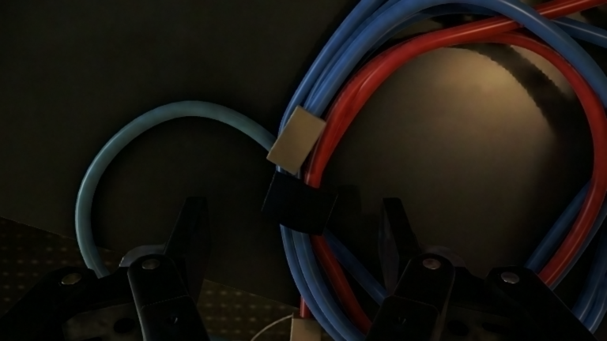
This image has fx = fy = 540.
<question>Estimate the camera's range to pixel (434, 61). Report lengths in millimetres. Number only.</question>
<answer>199</answer>
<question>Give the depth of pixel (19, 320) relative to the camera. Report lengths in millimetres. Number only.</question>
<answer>120</answer>
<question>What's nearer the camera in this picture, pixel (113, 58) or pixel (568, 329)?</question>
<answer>pixel (568, 329)</answer>
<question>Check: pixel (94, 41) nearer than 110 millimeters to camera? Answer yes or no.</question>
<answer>No.</answer>
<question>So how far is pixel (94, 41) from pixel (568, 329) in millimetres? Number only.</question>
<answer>178</answer>
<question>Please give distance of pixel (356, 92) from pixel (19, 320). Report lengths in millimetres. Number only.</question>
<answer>117</answer>
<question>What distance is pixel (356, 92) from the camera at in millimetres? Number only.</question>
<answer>180</answer>
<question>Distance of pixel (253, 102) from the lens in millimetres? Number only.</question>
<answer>201</answer>
